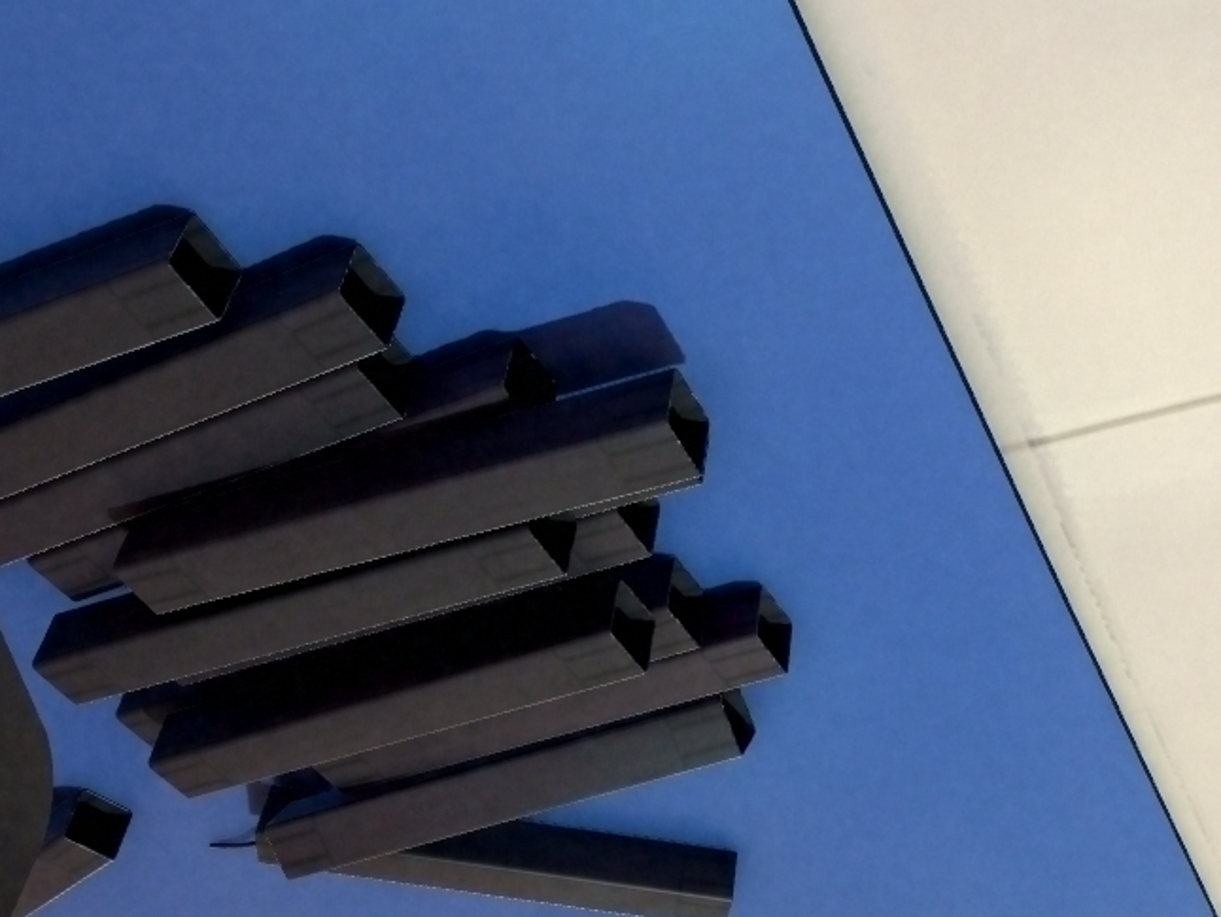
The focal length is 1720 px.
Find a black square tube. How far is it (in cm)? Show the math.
Position in the image: (467, 475)
Edges: (119, 577), (706, 416)
Apparent size = sqrt((706 - 119)**2 + (577 - 416)**2) = 609 px
Actual size ~ 16.8 cm
Distance = focal length * actual size / apparent size = 1720 * 16.8 / 609 = 47.4 cm
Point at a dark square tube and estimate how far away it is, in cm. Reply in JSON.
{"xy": [129, 483], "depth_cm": 47.5}
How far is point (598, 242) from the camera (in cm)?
43.5
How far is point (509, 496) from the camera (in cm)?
44.0
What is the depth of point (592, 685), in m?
0.495
